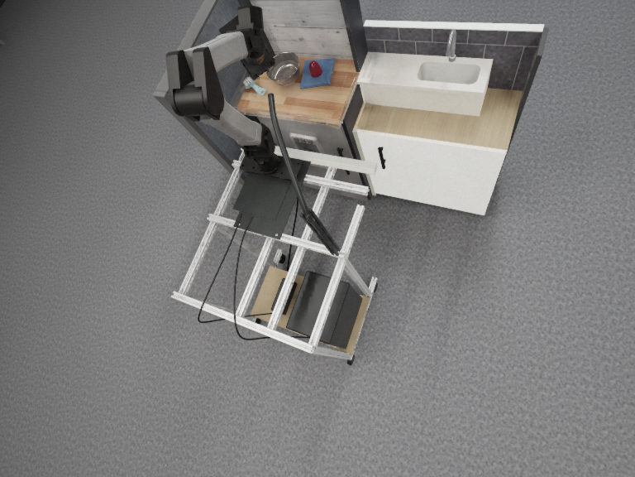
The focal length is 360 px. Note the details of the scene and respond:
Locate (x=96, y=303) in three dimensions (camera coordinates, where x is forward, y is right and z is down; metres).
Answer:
(1.883, -1.151, 0.338)

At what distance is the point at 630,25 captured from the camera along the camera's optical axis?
1.58 m

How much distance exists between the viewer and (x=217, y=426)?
1.50m

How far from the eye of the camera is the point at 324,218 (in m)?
1.68

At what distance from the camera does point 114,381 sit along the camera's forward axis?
1.70 m

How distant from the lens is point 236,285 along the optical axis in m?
1.69

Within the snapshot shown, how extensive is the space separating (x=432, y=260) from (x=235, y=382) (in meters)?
0.97

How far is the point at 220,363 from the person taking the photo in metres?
1.58

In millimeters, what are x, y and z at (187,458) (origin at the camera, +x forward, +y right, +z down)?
(1485, -534, 901)

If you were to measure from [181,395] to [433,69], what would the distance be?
160.3cm

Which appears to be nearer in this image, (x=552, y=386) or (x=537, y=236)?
(x=552, y=386)

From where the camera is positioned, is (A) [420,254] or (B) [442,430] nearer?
(B) [442,430]

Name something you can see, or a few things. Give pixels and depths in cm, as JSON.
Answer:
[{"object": "white cupboard", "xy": [417, 174], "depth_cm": 133.1}, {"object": "metal bowl", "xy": [287, 74], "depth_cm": 122.3}, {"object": "blue cloth", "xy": [315, 83], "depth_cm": 116.8}]

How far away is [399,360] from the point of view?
4.547ft

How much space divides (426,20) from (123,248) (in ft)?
6.62

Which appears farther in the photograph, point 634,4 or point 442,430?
point 634,4

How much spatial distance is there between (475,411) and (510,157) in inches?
39.99

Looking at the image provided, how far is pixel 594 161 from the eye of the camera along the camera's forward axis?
143.2 centimetres
